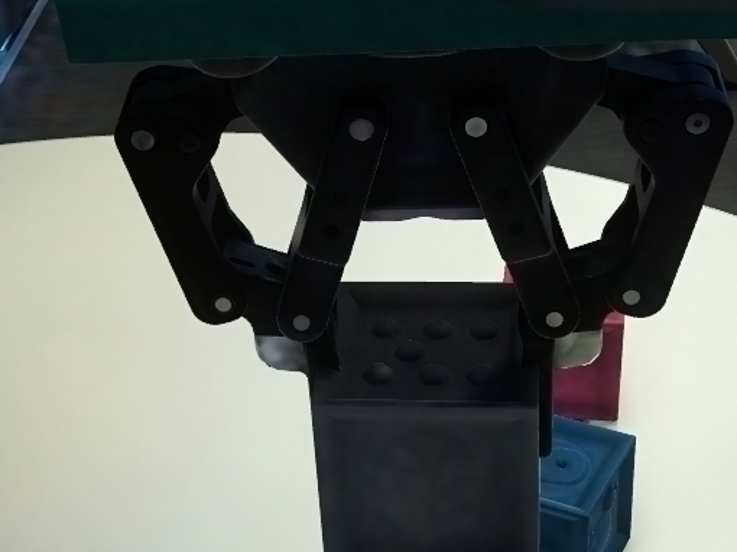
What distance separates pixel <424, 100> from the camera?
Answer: That's 406 millimetres.
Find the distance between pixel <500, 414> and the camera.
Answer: About 429 millimetres from the camera.
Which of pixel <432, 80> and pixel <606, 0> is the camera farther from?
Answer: Pixel <432, 80>, by depth.
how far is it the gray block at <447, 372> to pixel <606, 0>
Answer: It's about 165 millimetres.
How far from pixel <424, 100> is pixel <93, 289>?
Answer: My estimate is 529 millimetres.
